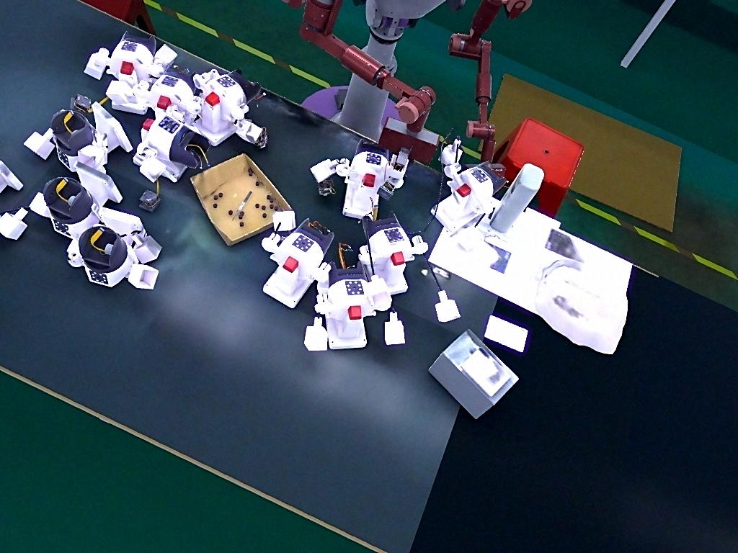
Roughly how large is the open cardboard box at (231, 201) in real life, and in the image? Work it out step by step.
Actual size ≈ 21.9 cm
Edge pixels: (207, 215), (269, 181)
Size in the image = √((269 - 207)² + (215 - 181)²) = 71 px
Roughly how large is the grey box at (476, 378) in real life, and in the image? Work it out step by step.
Actual size ≈ 19.3 cm
Edge pixels: (446, 348), (498, 400)
Size in the image = √((498 - 446)² + (400 - 348)²) = 74 px
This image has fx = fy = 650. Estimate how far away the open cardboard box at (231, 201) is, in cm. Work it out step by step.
Distance from the camera = focal length · actual size / size in the image = 650 · 21.9 / 71 = 200.5 cm
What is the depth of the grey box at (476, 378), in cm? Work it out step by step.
Distance from the camera = focal length · actual size / size in the image = 650 · 19.3 / 74 = 169.5 cm
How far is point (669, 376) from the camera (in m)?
2.04
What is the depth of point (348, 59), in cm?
169.1
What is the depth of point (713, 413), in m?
2.00
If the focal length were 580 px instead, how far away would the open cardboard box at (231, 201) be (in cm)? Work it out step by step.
Distance from the camera = focal length · actual size / size in the image = 580 · 21.9 / 71 = 178.9 cm
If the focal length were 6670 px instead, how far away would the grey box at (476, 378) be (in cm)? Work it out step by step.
Distance from the camera = focal length · actual size / size in the image = 6670 · 19.3 / 74 = 1739.6 cm
